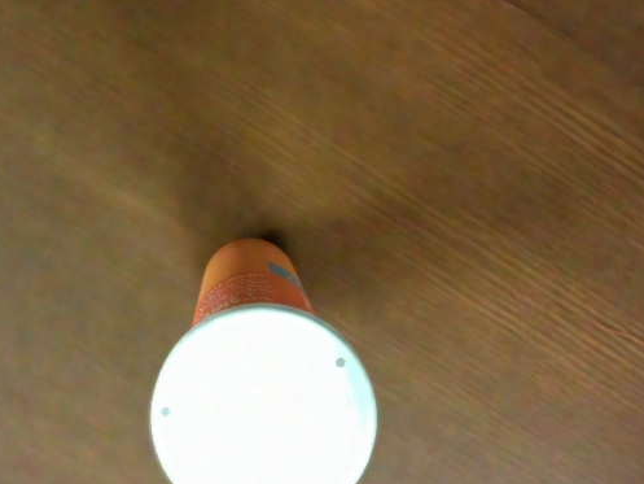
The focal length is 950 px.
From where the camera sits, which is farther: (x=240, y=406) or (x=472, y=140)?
(x=472, y=140)

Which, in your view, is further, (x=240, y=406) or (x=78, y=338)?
(x=78, y=338)

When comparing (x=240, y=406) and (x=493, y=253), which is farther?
(x=493, y=253)

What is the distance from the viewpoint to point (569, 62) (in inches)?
11.02

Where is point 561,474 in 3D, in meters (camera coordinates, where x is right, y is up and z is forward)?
(0.069, -0.068, 0.293)

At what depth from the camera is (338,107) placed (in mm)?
275

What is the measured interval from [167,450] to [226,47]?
0.506 ft

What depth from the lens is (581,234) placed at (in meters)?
0.286

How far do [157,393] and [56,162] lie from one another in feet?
0.475

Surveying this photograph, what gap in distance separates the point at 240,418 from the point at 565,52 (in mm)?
177

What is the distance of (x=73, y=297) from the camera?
0.900ft

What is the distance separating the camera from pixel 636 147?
28.4cm

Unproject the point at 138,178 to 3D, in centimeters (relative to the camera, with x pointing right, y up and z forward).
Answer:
(-5.3, 1.8, 27.2)

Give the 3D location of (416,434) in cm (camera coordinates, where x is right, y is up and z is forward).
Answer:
(2.7, -5.6, 28.8)

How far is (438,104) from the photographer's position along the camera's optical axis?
27.8cm

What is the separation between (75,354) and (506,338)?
12.6 centimetres

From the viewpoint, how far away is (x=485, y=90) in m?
0.279

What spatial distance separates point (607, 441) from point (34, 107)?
0.193 meters

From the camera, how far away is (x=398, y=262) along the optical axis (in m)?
0.282

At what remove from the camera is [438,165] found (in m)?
0.280
